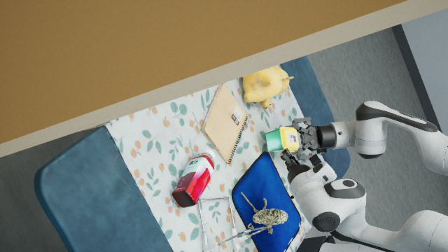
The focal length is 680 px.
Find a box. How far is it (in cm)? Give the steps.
Position in the image: (274, 143)
Edges: (266, 139), (298, 139)
Span in pixels = 298 - 266 = 32 px
Actual span ≈ 10.2 cm
Depth = focal length * actual span / span in pixels = 680 * 10.2 / 32 = 216.7 cm
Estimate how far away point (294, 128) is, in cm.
218.6
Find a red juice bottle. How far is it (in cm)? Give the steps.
Position in the image: (196, 169)
Edges: (182, 173), (206, 186)
Span in pixels = sqrt((206 - 182)^2 + (186 - 173)^2) = 27 px
Actual span ≈ 7.2 cm
Depth = focal length * actual span / span in pixels = 680 * 7.2 / 27 = 181.3 cm
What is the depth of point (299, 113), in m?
2.450
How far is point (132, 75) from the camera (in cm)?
100.5
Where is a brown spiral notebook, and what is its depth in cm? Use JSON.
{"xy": [227, 114], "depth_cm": 207.0}
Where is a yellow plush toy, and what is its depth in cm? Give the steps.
Position in the image: (273, 81)
Edges: (253, 102), (274, 67)
Span in pixels = sqrt((274 - 253)^2 + (102 - 67)^2) = 41 px
Actual span ≈ 13.1 cm
Depth = focal length * actual span / span in pixels = 680 * 13.1 / 41 = 217.3 cm
